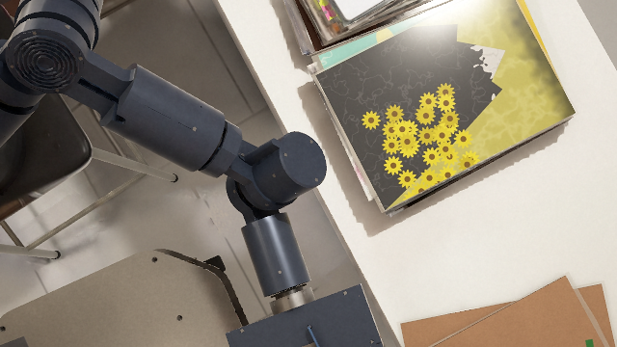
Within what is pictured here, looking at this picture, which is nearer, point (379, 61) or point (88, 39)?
point (88, 39)

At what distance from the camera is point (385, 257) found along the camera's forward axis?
105.7cm

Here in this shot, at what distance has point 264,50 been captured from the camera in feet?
3.532

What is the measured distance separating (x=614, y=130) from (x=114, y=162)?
970 millimetres

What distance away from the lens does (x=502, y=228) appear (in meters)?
1.061

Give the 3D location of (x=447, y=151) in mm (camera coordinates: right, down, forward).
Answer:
(186, -29, 1000)

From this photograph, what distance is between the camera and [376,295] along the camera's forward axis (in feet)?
3.455

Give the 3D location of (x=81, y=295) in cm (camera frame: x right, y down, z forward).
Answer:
(-50.1, 26.9, 165.5)

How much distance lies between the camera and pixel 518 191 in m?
1.065

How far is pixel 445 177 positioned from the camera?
0.998 m

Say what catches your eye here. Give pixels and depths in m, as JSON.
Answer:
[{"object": "turquoise poster", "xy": [324, 59], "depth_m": 1.012}, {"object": "black stool", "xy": [57, 124], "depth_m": 1.378}]

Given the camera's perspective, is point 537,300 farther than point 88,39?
Yes

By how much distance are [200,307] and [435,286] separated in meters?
0.744

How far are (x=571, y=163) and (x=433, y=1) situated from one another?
0.302m

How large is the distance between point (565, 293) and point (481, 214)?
0.520 feet

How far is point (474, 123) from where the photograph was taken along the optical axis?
1003 millimetres

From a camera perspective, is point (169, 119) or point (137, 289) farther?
point (137, 289)

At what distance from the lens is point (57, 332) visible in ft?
5.410
